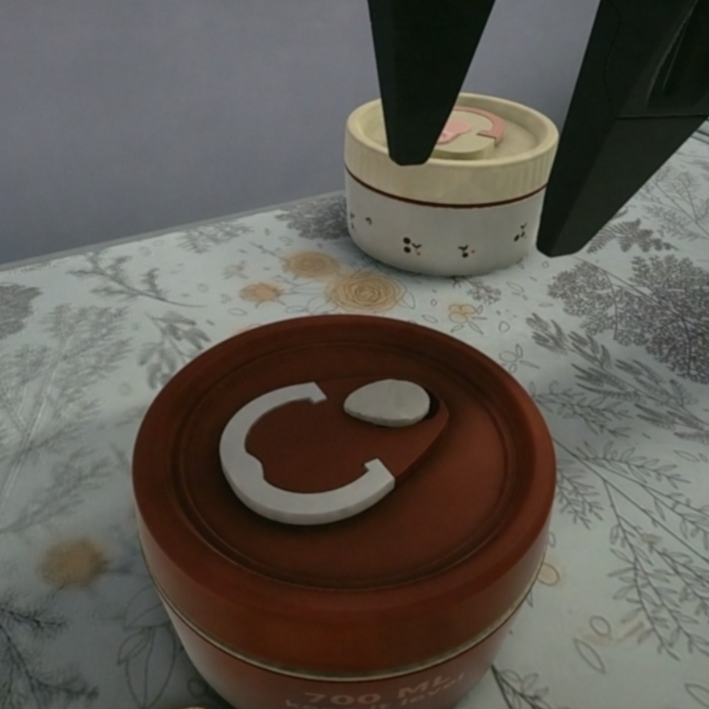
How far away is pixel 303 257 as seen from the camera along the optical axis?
1.273 ft

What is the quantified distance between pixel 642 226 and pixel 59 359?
0.34 metres

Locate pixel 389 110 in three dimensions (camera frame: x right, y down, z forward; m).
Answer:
(0.009, -0.063, 0.176)

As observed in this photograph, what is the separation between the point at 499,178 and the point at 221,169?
0.23 m

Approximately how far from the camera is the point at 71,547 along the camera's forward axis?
23.0cm

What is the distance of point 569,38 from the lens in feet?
1.89

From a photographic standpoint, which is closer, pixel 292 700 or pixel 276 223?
pixel 292 700

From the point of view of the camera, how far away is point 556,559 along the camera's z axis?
23.1 cm

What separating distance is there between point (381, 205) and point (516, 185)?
70mm

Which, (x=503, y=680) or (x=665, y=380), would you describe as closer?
(x=503, y=680)

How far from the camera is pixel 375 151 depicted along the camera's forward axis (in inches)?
13.70

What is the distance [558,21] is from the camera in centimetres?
56.1

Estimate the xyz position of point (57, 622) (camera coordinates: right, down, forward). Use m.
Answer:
(-0.092, 0.083, 0.208)

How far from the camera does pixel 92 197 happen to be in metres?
0.45

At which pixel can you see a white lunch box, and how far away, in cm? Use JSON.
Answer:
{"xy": [439, 239], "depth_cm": 35.9}

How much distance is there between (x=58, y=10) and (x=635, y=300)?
359mm

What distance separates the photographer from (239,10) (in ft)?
1.42

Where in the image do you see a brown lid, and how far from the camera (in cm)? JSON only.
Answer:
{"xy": [295, 472], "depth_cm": 17.5}

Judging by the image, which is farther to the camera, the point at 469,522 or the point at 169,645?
the point at 169,645
